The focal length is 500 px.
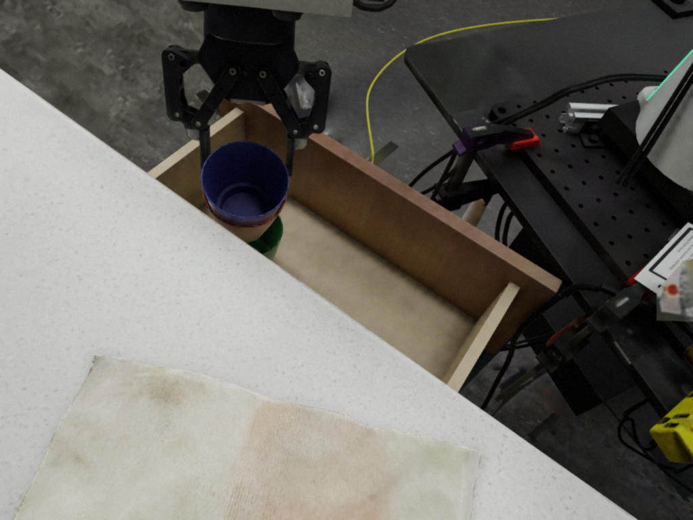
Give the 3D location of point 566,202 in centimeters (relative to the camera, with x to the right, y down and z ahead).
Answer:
(23.5, -6.2, 53.9)

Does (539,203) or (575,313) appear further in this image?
(575,313)

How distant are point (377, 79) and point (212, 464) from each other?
1.823m

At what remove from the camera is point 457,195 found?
1.993ft

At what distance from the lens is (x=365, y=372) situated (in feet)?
1.297

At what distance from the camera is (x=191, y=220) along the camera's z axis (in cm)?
44.8

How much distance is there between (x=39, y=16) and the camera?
1884 mm

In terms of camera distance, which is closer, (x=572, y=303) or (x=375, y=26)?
(x=572, y=303)

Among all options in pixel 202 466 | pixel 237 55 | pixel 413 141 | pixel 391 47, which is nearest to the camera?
pixel 202 466

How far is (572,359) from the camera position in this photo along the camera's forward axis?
4.189 feet

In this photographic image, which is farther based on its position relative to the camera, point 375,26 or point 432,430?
point 375,26

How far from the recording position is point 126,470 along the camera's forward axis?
335 mm

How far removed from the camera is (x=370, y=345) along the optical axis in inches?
16.06

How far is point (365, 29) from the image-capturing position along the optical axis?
6.920 ft

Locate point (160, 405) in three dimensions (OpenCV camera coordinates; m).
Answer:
(-0.133, 0.104, 0.360)

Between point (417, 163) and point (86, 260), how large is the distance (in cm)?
144.4

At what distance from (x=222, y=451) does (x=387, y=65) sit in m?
1.889

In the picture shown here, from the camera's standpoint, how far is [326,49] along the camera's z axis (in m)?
2.005

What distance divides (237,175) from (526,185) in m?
0.315

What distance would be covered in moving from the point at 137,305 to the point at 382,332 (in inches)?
11.32

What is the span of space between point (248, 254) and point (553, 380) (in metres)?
1.184

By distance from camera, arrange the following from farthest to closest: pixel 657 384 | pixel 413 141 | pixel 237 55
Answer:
pixel 413 141 > pixel 657 384 > pixel 237 55

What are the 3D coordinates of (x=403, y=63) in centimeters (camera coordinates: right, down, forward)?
(22.7, -78.7, 202.1)
